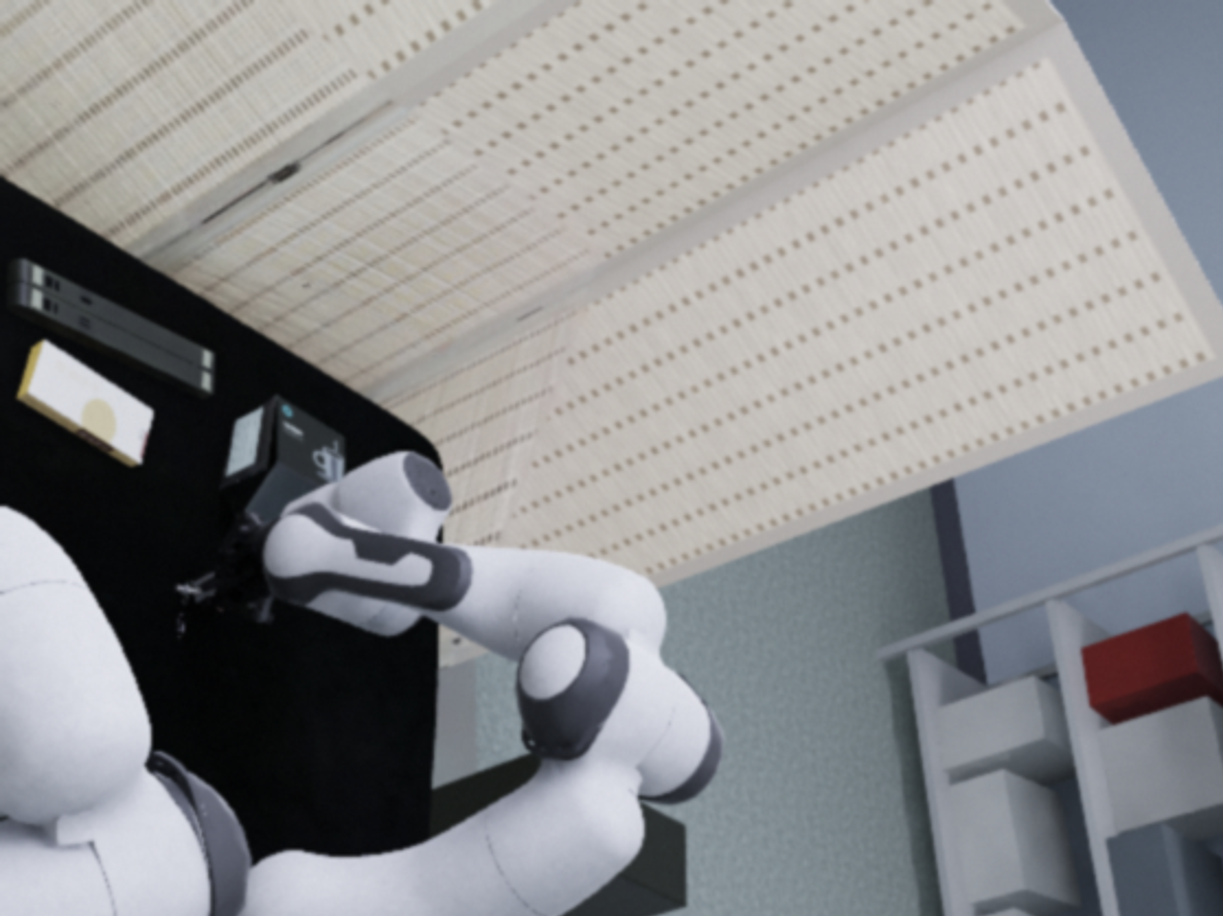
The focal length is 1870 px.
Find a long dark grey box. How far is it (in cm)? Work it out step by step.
Location: (147, 340)
Edges: (6, 280), (214, 382)
Apparent size = sqrt((214 - 6)^2 + (382 - 280)^2) = 232 px
True size: about 27.5 cm
Distance from the camera = focal length * true size / apparent size = 1870 * 27.5 / 232 = 221.7 cm
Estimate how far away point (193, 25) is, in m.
2.244
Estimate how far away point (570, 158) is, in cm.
240.3
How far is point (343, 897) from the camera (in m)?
1.557
